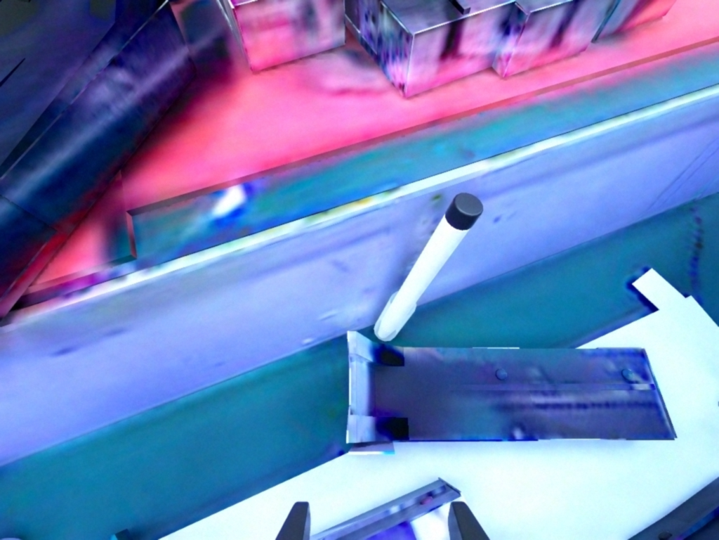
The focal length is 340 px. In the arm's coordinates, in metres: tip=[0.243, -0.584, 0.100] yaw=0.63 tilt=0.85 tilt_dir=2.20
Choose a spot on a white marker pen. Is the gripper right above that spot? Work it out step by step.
White marker pen: at (459, 215)
Where the gripper would land: (370, 472)
Gap right in the image ~ 0.025 m
Gap up in the image ~ 0.084 m
Image right, in the arm's axes = (cos(yaw), sin(yaw)) = (cos(0.63), sin(0.63)) = (0.808, 0.589)
Image up, in the arm's axes = (-sin(yaw), cos(yaw)) = (-0.589, 0.808)
Move = gap right * image right + gap up * image up = 0.025 * (0.808, 0.589) + 0.084 * (-0.589, 0.808) = (-0.029, 0.083) m
New position = tip + move = (0.243, -0.584) + (-0.029, 0.083) = (0.214, -0.501) m
Length of the move = sqrt((-0.029)**2 + 0.083**2) = 0.088 m
Lined up (within 0.02 m)? 0.088 >= 0.02, so no
